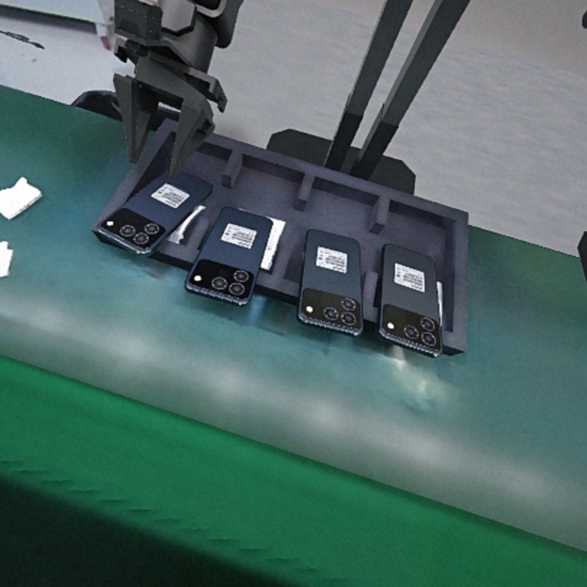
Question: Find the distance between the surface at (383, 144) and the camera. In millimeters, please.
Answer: 828

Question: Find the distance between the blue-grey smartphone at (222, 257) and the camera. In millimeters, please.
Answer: 352

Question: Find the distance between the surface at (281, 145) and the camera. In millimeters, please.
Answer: 1162

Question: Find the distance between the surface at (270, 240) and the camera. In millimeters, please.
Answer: 414

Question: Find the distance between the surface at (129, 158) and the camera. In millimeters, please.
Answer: 298

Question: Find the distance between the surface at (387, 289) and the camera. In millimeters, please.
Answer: 389

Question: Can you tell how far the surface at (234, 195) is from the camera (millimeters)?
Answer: 433

